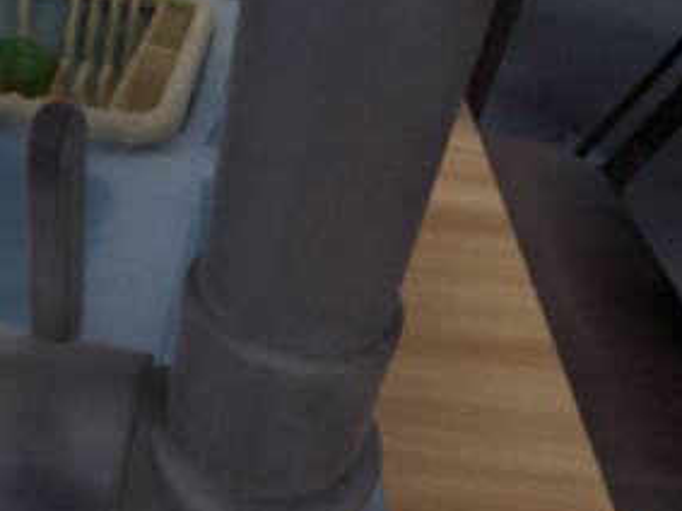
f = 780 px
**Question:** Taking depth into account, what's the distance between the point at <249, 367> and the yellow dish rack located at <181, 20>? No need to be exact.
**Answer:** 11 inches

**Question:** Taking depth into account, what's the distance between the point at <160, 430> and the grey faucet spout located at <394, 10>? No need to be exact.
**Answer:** 2 inches

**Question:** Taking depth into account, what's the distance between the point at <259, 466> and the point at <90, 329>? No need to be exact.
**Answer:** 4 inches

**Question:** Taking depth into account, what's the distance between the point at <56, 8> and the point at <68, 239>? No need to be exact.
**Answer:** 11 inches

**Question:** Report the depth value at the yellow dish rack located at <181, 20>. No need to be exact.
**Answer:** 13 inches

